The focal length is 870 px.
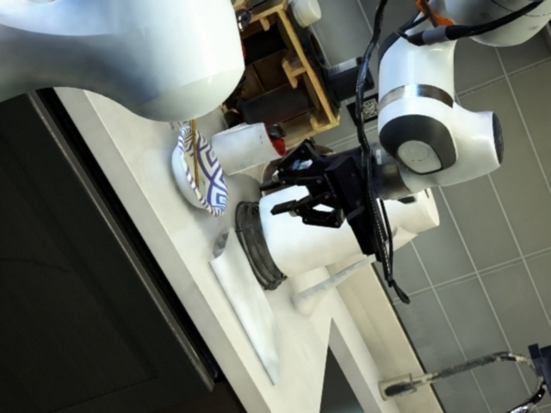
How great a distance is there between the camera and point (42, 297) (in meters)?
1.287

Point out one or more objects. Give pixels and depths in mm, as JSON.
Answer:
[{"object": "black wire towel holder", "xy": [253, 204], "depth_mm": 1560}, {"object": "white paper napkin", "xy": [253, 317], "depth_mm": 1404}]

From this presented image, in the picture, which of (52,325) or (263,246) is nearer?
(52,325)

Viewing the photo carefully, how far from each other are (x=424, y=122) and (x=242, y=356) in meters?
0.510

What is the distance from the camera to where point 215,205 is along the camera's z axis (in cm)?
140.2

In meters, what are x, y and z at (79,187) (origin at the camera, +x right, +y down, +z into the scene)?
(-0.268, -0.027, 1.192)

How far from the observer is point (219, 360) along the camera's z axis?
1350mm

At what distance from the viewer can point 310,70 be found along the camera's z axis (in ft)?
5.294

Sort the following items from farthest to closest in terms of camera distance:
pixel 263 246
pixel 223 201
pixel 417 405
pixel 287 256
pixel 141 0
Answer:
1. pixel 417 405
2. pixel 263 246
3. pixel 287 256
4. pixel 223 201
5. pixel 141 0

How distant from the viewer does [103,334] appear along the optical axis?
4.277ft

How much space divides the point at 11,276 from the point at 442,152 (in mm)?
651

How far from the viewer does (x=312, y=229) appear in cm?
147.6

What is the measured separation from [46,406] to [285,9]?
0.810 meters

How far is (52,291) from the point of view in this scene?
127.9cm

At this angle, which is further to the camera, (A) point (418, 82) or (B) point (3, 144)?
(B) point (3, 144)

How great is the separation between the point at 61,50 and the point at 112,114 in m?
0.597

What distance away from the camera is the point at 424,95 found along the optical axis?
105.2 centimetres

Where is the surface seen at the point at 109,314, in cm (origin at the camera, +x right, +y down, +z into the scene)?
(-24.5, 16.0, 128.6)
